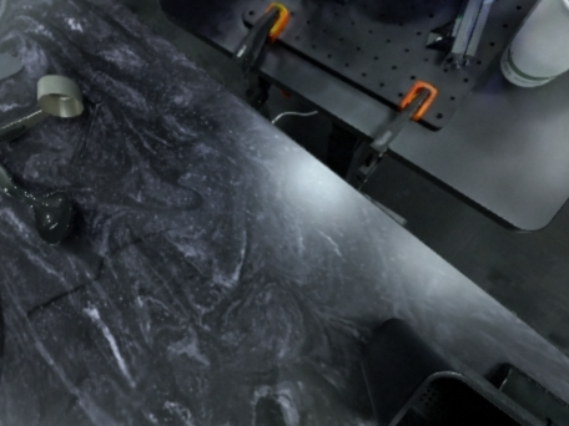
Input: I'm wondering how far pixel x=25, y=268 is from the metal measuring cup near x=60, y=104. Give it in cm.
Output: 19.9 cm
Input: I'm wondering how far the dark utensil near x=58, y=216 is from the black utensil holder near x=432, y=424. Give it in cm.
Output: 42.6 cm
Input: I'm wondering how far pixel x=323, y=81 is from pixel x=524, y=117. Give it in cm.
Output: 23.5 cm
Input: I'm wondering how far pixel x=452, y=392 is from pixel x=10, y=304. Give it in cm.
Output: 46.6 cm
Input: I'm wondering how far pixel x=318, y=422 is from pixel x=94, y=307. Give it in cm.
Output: 25.9 cm
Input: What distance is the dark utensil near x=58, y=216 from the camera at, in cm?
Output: 31.0 cm
